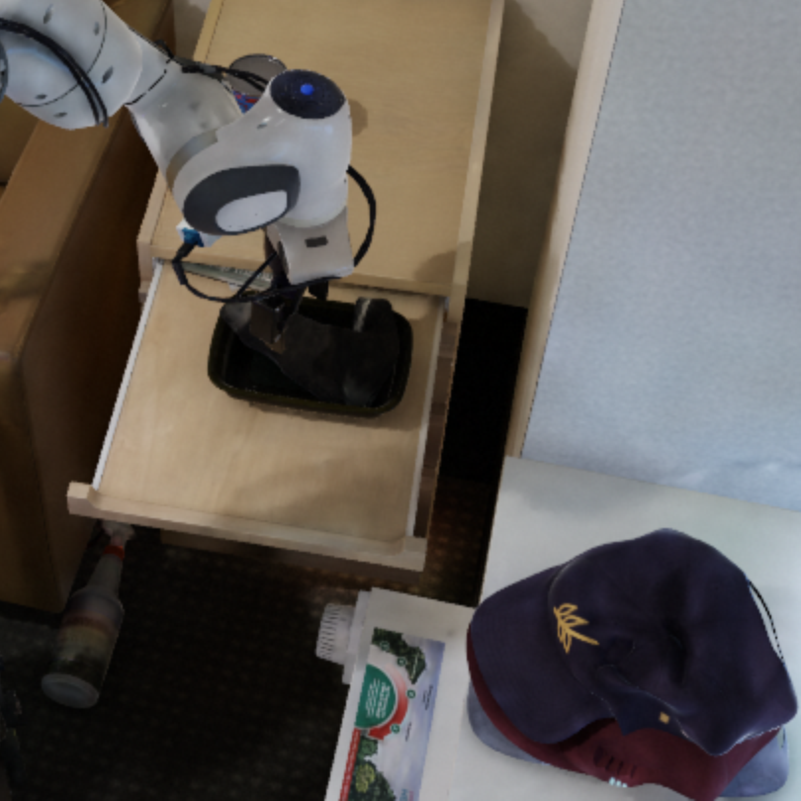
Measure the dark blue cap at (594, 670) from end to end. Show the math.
True span: about 24.7 cm
Endpoints: (496, 701), (770, 615)
Span in the image = sqrt((770 - 496)^2 + (701 - 615)^2) = 287 px
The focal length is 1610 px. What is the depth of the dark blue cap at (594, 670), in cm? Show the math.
Depth = focal length * true span / span in the image = 1610 * 24.7 / 287 = 138.6 cm
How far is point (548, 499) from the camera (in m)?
1.630
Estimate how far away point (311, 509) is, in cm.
172.7
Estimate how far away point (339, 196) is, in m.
1.551
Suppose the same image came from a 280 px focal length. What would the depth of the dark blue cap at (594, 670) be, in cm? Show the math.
Depth = focal length * true span / span in the image = 280 * 24.7 / 287 = 24.1 cm
